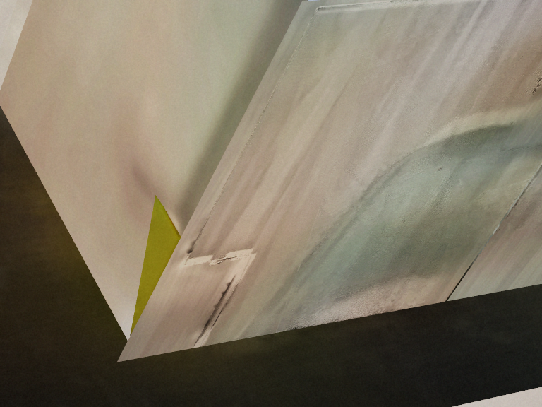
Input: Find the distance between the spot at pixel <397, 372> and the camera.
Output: 3.57 meters
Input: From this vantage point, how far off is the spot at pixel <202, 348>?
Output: 3.44 meters
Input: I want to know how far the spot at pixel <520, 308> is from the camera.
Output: 3.79 meters
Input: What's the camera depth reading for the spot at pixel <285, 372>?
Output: 3.48 meters
